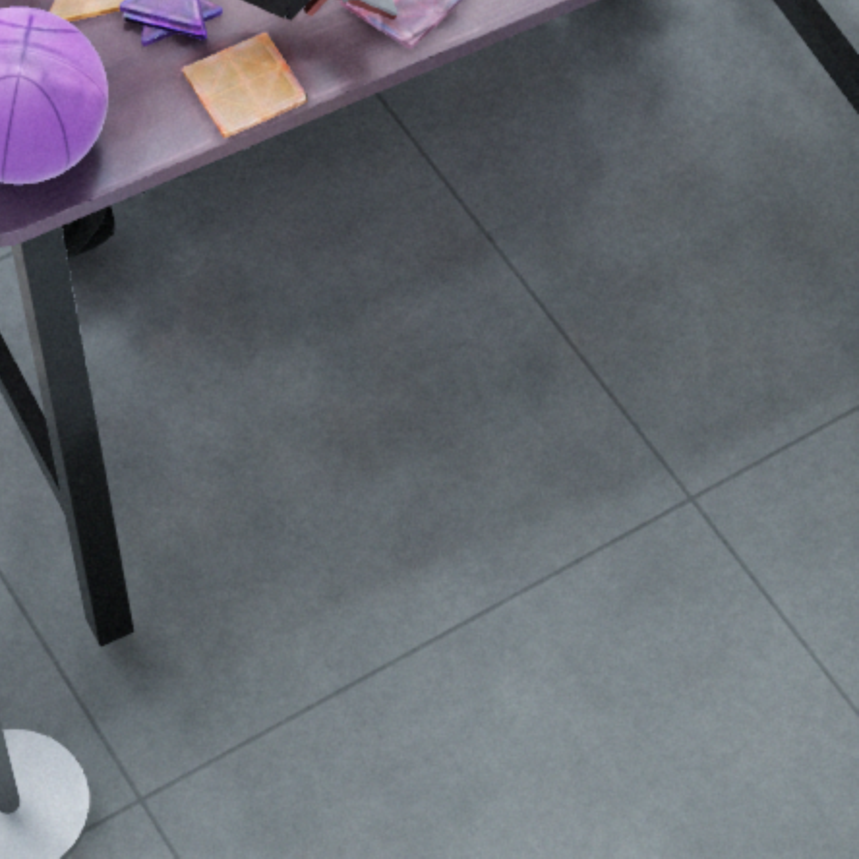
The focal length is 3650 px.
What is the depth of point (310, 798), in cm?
331.7
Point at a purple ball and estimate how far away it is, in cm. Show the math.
Pixel: (41, 82)
Opposite edges: (19, 7), (19, 183)
Apparent size = 183 - 7 = 176 px
Real size ≈ 13.4 cm
Depth = focal length * real size / apparent size = 3650 * 13.4 / 176 = 277.9 cm
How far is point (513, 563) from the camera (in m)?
3.442
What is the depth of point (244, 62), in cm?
288.4
